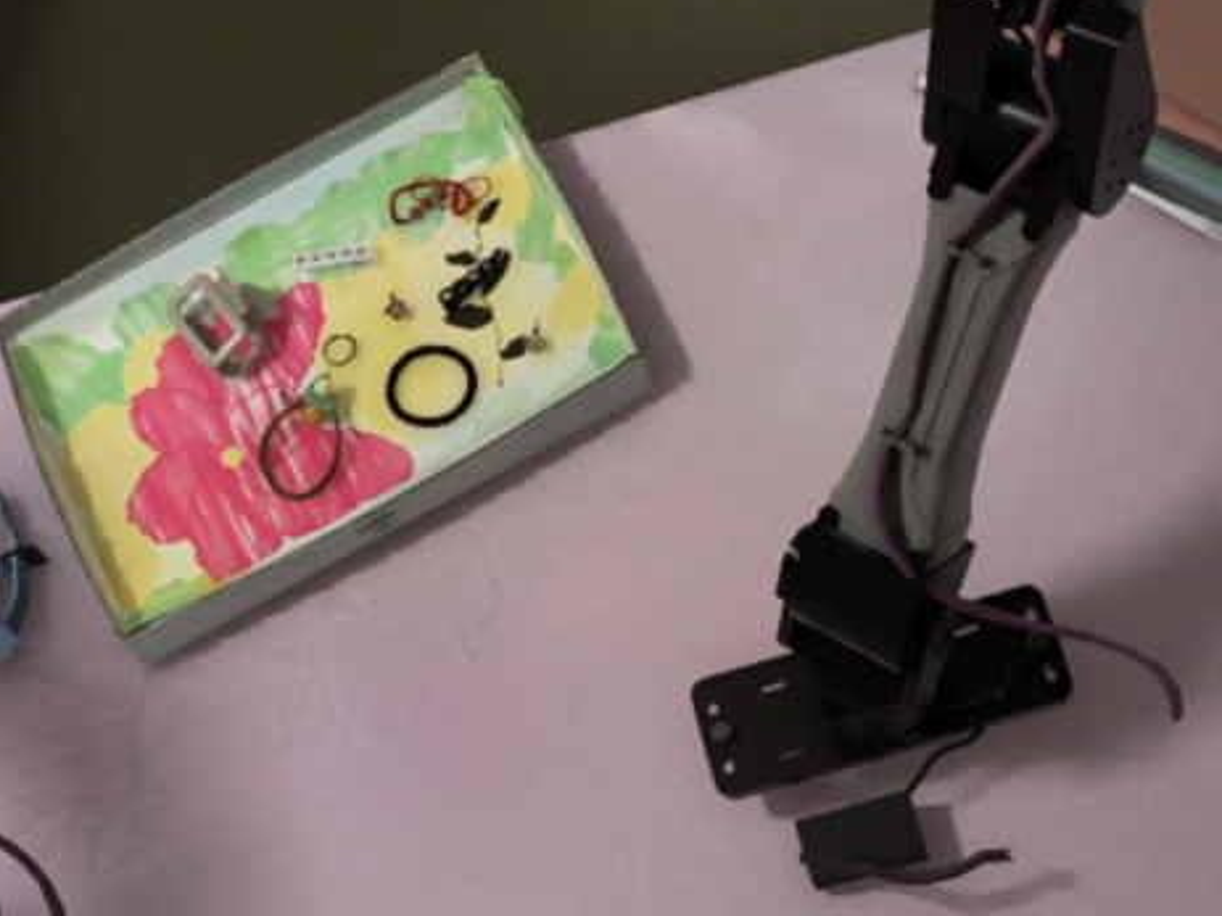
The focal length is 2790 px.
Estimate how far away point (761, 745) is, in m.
1.52
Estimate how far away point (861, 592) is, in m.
1.40
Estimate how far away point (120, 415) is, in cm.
177.4
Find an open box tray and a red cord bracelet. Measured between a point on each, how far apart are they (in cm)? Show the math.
Open box tray: pixel (164, 505), depth: about 173.6 cm
Red cord bracelet: pixel (413, 215), depth: about 176.8 cm
Gap across the image: about 24.0 cm
Depth gap = 176.8 - 173.6 = 3.2 cm
Distance = sqrt(gap across the image^2 + depth gap^2) = sqrt(24.0^2 + 3.2^2) = 24.2 cm
